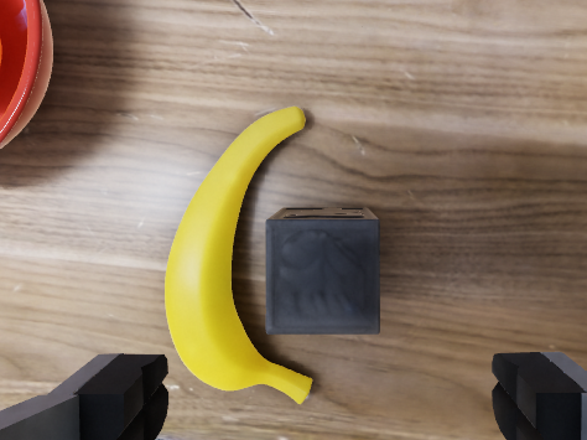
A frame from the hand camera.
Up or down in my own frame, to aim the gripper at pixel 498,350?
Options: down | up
down
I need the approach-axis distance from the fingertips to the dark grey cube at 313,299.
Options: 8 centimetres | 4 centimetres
8 centimetres
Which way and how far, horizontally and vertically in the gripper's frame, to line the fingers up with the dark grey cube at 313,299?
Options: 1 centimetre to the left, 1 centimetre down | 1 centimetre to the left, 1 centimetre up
1 centimetre to the left, 1 centimetre down
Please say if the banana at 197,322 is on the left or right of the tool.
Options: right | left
left
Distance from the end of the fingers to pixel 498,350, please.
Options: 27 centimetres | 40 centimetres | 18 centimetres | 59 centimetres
18 centimetres
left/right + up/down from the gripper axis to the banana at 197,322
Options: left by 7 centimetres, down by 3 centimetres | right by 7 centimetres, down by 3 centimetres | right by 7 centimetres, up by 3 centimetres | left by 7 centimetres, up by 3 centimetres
left by 7 centimetres, down by 3 centimetres
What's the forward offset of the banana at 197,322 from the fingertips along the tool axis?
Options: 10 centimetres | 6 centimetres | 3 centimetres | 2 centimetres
10 centimetres
